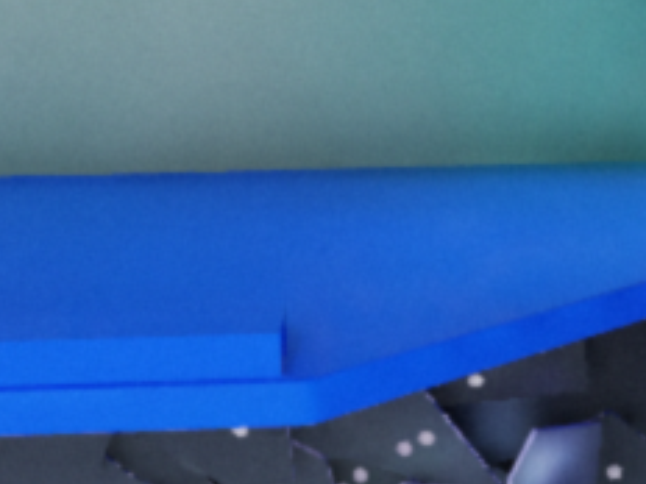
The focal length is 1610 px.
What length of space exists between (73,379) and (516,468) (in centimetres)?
7.2

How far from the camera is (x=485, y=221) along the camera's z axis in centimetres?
16.3

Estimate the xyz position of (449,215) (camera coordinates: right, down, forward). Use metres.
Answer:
(0.013, -0.003, 0.167)

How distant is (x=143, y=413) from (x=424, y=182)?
0.084 metres

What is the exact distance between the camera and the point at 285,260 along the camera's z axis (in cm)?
14.7

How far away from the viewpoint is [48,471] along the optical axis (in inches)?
6.83

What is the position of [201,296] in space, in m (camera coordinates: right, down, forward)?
(-0.010, 0.004, 0.134)

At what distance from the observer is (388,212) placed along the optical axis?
16.9 centimetres

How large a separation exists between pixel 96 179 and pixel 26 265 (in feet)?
0.162

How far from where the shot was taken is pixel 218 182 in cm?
19.3

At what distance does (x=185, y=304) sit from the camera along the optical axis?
0.132 m

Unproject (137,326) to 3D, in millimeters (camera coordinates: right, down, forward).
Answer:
(-13, 6, 113)

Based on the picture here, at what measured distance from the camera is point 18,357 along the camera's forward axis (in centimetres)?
11.0

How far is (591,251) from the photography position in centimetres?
14.7

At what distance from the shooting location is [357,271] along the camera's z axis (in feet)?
0.465

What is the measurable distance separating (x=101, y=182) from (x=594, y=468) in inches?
2.66

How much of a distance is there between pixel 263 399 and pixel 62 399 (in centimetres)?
1.3
